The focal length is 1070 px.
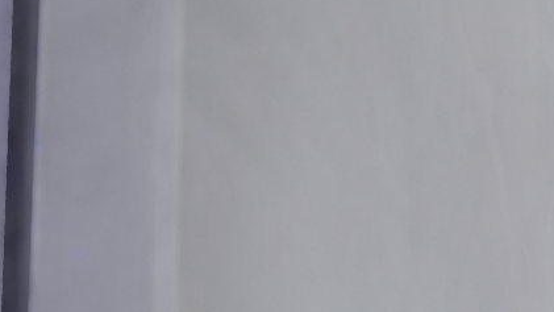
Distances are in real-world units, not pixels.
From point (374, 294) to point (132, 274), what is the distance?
119mm

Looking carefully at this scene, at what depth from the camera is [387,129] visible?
343 millimetres

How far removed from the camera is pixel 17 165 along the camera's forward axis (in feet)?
0.891

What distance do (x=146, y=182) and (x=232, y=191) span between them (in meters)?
0.027

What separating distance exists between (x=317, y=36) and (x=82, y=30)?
0.079 metres

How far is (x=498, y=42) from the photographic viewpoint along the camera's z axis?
18.94 inches

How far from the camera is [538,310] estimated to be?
53.6 centimetres

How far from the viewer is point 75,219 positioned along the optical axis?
0.232m

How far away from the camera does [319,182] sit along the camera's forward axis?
29.2 cm

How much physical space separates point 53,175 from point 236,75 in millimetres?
48

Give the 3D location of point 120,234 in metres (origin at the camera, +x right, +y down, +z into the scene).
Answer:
(-0.033, 0.017, 0.227)

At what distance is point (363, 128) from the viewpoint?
0.324 meters

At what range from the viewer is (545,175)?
0.564 meters

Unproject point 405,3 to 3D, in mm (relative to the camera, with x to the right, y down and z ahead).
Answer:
(44, -52, 366)

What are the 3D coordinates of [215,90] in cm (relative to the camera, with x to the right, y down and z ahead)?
(-1.4, -1.5, 24.2)

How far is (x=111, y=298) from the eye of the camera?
0.226 meters
